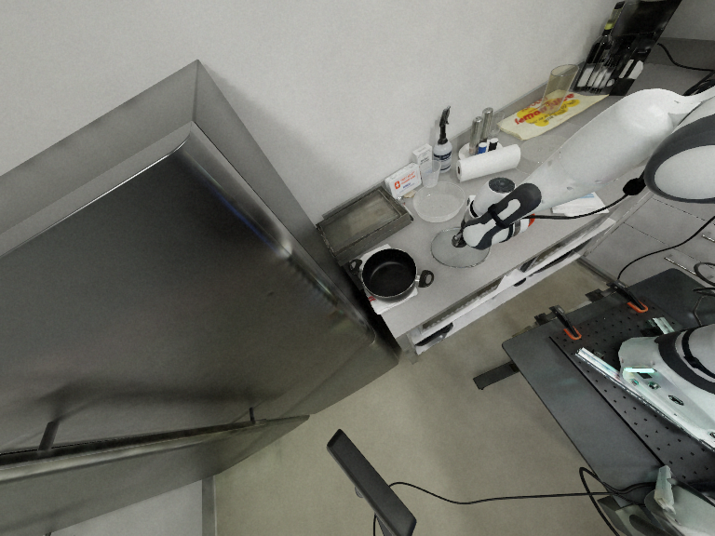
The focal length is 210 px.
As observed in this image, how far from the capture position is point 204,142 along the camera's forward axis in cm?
25.8

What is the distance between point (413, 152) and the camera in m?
1.189

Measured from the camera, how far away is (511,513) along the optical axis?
3.773 ft

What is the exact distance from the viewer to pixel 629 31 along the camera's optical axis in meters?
1.067

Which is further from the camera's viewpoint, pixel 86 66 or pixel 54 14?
pixel 86 66

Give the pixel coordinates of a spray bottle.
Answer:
[444, 156]

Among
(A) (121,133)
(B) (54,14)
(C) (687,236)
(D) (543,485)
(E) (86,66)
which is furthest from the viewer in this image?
(D) (543,485)

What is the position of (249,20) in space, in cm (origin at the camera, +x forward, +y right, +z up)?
(64.6, -32.8, 74.8)

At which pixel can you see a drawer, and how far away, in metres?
(634,241), 1.236 metres

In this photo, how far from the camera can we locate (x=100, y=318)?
1.012 ft

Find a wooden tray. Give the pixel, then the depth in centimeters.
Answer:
[356, 219], 122.9 centimeters

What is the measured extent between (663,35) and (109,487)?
3306 mm

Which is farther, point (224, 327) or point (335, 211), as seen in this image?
point (335, 211)

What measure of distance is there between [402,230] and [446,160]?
485 millimetres

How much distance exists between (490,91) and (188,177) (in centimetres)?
155.8

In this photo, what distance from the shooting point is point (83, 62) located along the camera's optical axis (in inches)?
22.70

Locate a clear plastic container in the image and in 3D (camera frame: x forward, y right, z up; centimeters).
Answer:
(447, 195), at (118.3, 49.8, 40.0)

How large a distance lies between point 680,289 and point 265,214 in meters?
1.180

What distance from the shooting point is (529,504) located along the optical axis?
1146 mm

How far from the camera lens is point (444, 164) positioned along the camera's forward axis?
122.9 cm

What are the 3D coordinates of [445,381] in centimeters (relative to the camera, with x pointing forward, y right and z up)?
(152.8, 63.0, -81.1)
